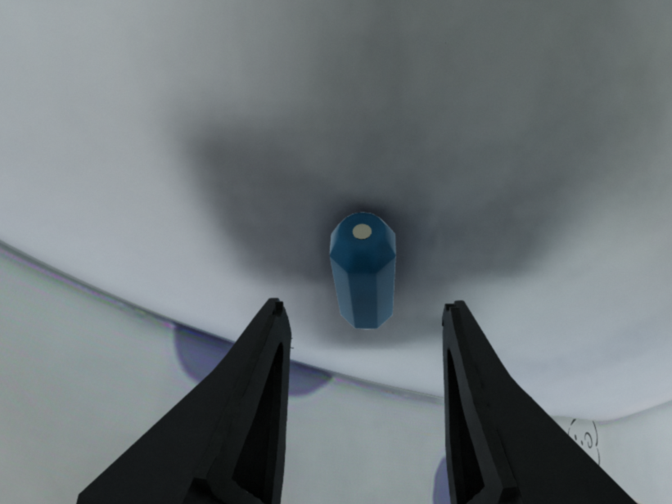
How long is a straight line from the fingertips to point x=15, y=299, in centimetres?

16.1 centimetres

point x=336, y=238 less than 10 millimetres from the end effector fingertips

No

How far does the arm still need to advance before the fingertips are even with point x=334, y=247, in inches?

0.3 inches

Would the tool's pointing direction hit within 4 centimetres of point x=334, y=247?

Yes

